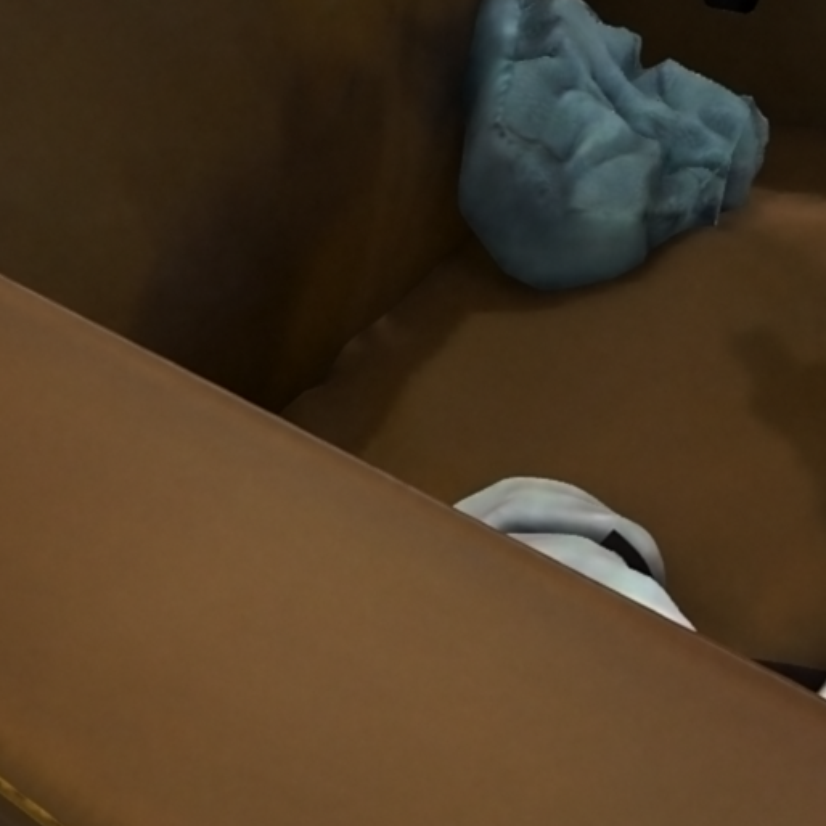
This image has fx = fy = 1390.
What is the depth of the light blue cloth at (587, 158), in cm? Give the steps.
True size: about 13.1 cm
Edges: (464, 81), (694, 226)
Apparent size = sqrt((694 - 464)^2 + (226 - 81)^2) = 272 px
Distance = focal length * true size / apparent size = 1390 * 13.1 / 272 = 66.9 cm
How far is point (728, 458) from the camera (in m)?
0.55
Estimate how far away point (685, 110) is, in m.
0.68
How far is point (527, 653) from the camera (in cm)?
23.7
